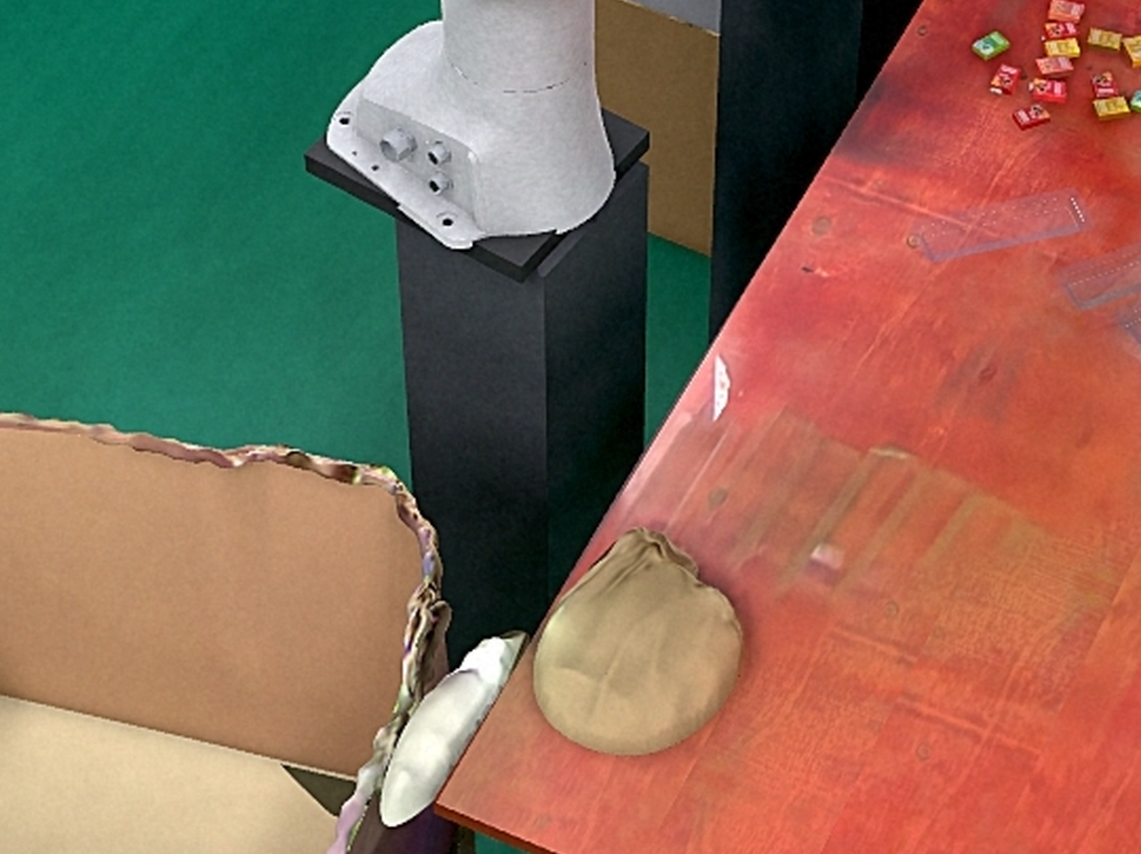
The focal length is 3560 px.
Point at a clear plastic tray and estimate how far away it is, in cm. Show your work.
Location: (1021, 230)
Edge pixels: (915, 242), (1088, 207)
Size in the image = sqrt((1088 - 915)^2 + (242 - 207)^2) = 177 px
True size: about 13.8 cm
Distance from the camera = focal length * true size / size in the image = 3560 * 13.8 / 177 = 277.6 cm
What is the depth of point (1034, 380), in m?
2.608
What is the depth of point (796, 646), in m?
2.450
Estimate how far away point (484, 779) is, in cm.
237.5
